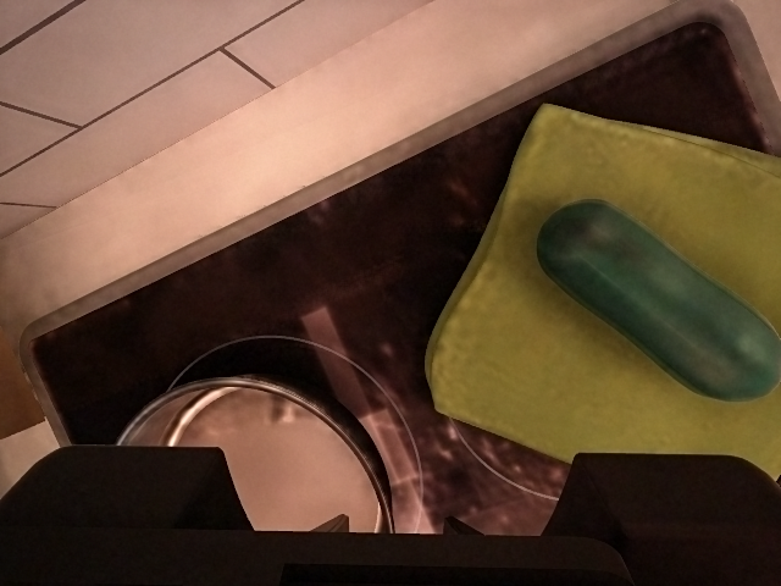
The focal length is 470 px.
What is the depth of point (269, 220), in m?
0.165
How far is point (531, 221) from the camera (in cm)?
14.5
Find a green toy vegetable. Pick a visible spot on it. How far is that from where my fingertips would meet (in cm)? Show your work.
Where the fingertips would meet: at (396, 526), depth ≈ 15.2 cm
Green toy vegetable: at (660, 297), depth ≈ 11.7 cm
Forward = object depth - fingertip depth = 11.7 - 15.2 = -3.5 cm
Right of the fingertips ≈ 6.5 cm
Down from the fingertips ≈ -7.4 cm
Total distance = √(forward² + right² + down²) = √((-3.5)² + 6.5² + (-7.4)²) = 10.5 cm
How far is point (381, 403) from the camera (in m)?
0.166
